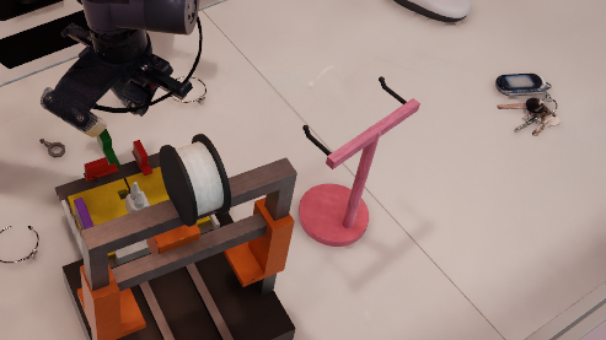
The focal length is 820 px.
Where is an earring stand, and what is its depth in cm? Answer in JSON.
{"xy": [323, 221], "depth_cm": 96.4}
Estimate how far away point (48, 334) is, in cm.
85.8
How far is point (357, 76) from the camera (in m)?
1.16
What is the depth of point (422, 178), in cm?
103.2
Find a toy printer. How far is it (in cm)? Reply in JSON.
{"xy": [170, 291], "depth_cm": 86.3}
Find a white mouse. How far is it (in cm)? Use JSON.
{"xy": [448, 1], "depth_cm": 123.6}
